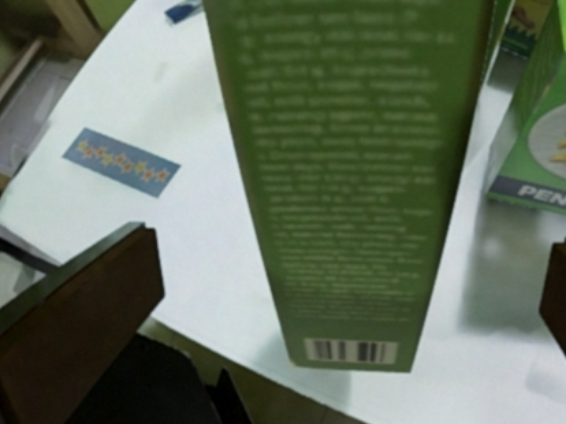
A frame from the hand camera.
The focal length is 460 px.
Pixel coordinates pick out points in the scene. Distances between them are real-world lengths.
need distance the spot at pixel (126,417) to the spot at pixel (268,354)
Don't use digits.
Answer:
twenty-one inches
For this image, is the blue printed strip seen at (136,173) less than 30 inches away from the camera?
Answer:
yep
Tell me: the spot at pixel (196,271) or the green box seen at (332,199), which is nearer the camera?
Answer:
the green box seen at (332,199)
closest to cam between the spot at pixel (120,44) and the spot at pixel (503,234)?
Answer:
the spot at pixel (503,234)
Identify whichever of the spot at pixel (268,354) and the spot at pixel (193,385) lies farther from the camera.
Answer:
the spot at pixel (193,385)
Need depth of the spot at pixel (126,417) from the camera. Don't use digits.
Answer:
twenty-seven inches
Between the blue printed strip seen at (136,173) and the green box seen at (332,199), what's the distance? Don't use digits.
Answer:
eleven inches
